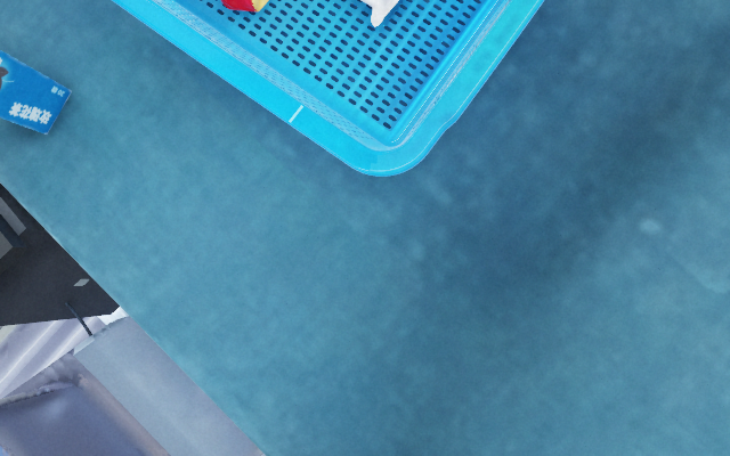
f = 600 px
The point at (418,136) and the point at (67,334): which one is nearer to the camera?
the point at (418,136)
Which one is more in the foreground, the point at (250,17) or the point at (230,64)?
the point at (230,64)
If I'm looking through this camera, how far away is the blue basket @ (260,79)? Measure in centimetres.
40.9 centimeters
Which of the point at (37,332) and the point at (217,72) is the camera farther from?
the point at (37,332)
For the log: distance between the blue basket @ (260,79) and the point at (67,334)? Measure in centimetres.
65.6 centimeters
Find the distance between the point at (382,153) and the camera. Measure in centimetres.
39.6 centimeters
